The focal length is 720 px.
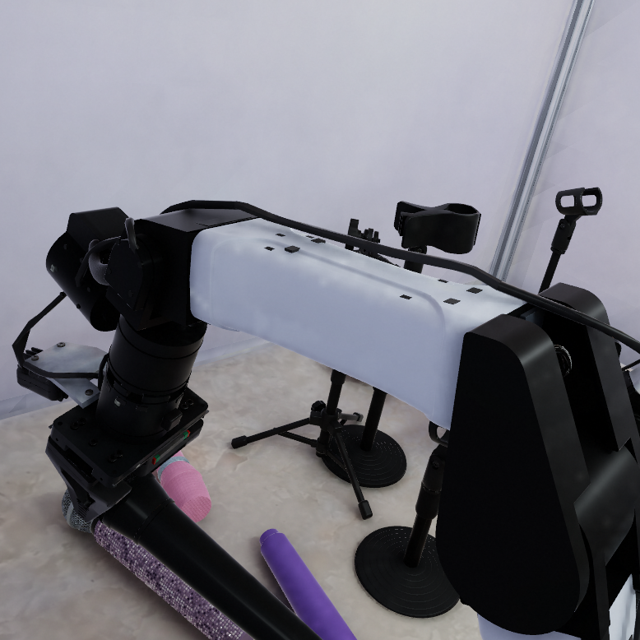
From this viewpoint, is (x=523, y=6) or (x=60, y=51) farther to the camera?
(x=523, y=6)

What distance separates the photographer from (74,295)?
0.49 m

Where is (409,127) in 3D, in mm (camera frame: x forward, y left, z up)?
(1154, -145, 313)

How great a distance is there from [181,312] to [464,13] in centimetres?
90.3

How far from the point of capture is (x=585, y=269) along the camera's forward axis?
1404mm

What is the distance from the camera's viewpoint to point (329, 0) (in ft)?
3.06

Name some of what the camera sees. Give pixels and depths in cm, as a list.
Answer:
- black tripod stand [331,419]: 86.7 cm
- black microphone [198,562]: 55.5 cm

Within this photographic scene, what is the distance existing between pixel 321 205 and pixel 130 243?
28.53 inches

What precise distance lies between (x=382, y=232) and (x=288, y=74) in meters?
0.37

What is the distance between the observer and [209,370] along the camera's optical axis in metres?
1.04

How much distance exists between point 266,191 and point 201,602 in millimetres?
567

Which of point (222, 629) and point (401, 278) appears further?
point (222, 629)

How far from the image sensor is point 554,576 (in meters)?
0.28

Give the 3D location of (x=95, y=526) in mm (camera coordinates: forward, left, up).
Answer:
(712, 217, -198)

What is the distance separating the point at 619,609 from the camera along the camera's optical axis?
0.32m

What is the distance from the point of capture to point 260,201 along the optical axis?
1020 millimetres

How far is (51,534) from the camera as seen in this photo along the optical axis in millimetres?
734

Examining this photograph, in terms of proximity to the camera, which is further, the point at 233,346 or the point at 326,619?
the point at 233,346
